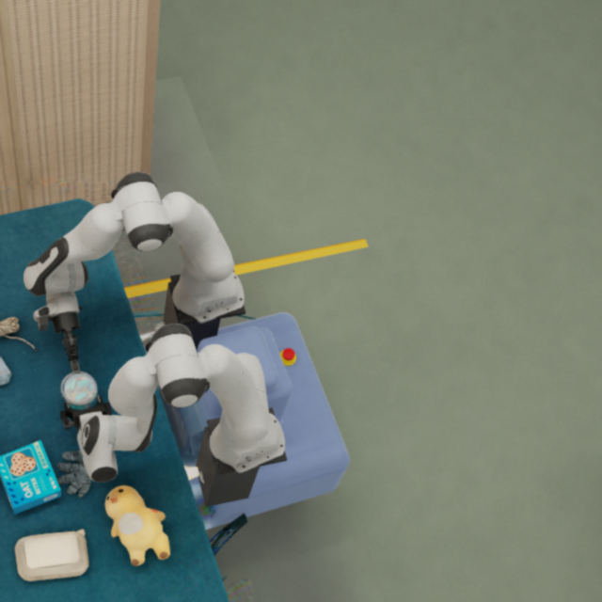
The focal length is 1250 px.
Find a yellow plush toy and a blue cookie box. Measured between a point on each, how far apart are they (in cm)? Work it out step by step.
Yellow plush toy: pixel (141, 534), depth ≈ 343.9 cm
Blue cookie box: pixel (20, 471), depth ≈ 352.2 cm
Difference across the image ≈ 38.7 cm
Depth difference = 352.2 − 343.9 = 8.3 cm
Distance = √(difference across the image² + depth difference²) = √(38.7² + 8.3²) = 39.6 cm
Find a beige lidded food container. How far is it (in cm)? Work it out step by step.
Position in the image: (68, 558)
Edges: (17, 559), (85, 552)
Span in the image = √((85 − 17)² + (559 − 552)²) = 68 px
Actual span ≈ 18.3 cm
Depth = focal length × actual span ÷ span in the image = 1250 × 18.3 ÷ 68 = 336.4 cm
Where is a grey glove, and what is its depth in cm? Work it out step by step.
Position in the image: (76, 471)
Edges: (64, 452), (80, 497)
Span in the image = √((80 − 64)² + (497 − 452)²) = 48 px
Actual span ≈ 14.2 cm
Depth = focal length × actual span ÷ span in the image = 1250 × 14.2 ÷ 48 = 369.8 cm
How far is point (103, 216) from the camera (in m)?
3.312
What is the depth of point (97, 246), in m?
3.367
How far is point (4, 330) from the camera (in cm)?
373.2
